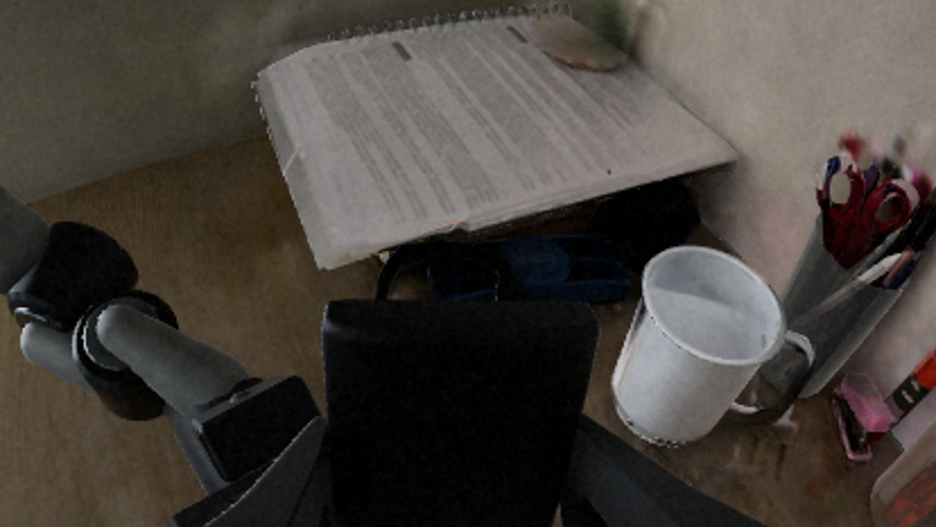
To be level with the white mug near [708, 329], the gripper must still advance 9.2 in.
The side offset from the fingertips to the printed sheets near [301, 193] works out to 2.6 in to the left.
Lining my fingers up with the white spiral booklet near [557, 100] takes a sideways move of 4.5 in to the right.
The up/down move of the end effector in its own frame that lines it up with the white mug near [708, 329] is 4.7 in down.
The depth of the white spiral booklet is 17.7 in.
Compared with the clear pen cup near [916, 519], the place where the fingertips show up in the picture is higher.
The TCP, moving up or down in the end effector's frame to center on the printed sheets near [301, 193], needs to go 2.5 in down.
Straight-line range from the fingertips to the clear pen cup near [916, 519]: 14.3 in.
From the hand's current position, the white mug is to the right.
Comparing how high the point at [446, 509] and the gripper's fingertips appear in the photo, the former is lower.
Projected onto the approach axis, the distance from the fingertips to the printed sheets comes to 12.0 in.
